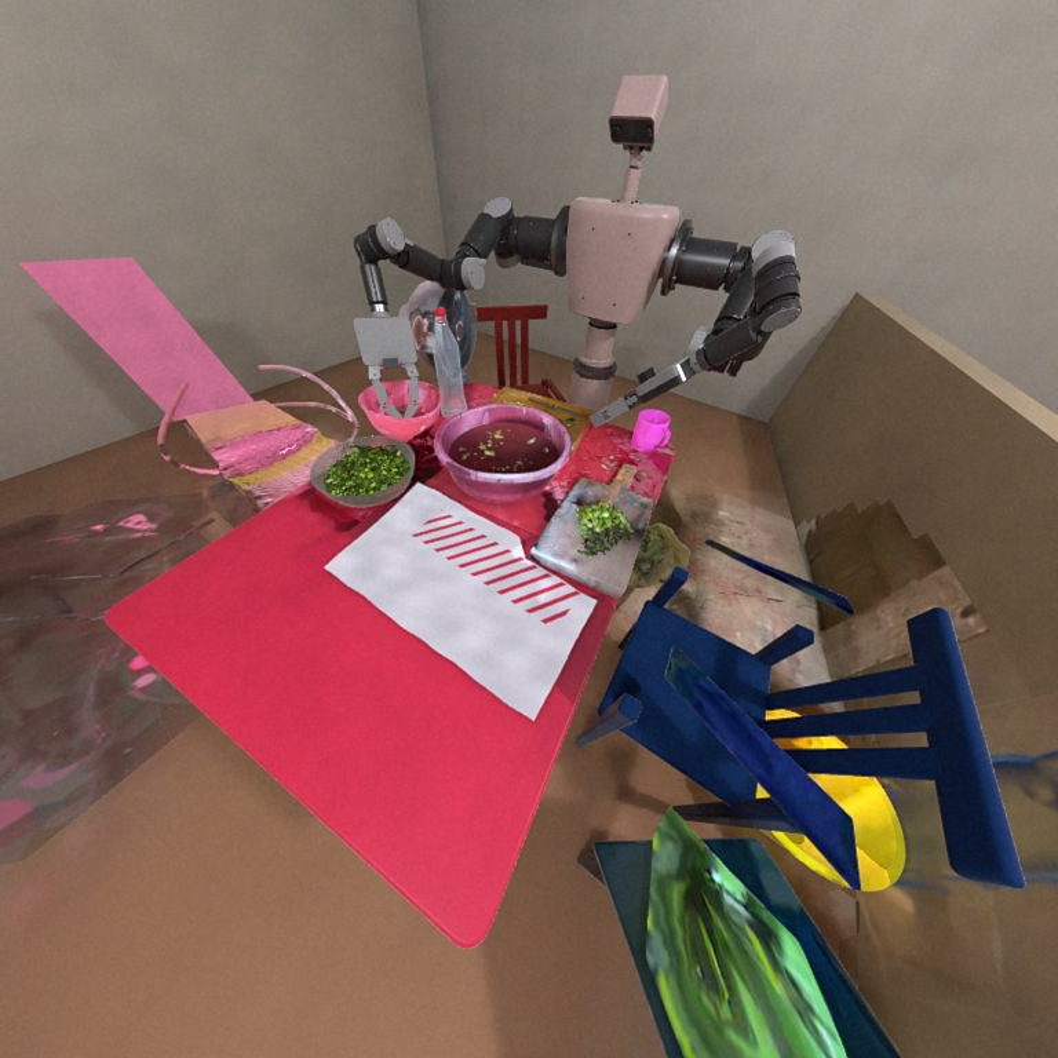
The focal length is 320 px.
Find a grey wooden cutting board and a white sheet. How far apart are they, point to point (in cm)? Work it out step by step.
Grey wooden cutting board: pixel (617, 564), depth ≈ 66.8 cm
White sheet: pixel (493, 602), depth ≈ 63.6 cm
Gap in the image plane ≈ 26.9 cm
Depth gap = 66.8 - 63.6 = 3.2 cm
Straight-line distance = √(gap in the image plane² + depth gap²) = √(26.9² + 3.2²) = 27.1 cm
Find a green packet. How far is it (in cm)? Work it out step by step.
Position in the image: (730, 938)
Edges: (653, 976), (780, 923)
Size in the image = √((780 - 653)² + (976 - 923)²) = 138 px
Actual size ≈ 22.9 cm
Depth = focal length × actual size / size in the image = 320 × 22.9 / 138 = 53.1 cm
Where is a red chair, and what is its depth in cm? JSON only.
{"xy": [518, 310], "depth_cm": 176.4}
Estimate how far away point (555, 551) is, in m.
0.687
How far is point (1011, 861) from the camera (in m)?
0.382
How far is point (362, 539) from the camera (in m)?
0.722
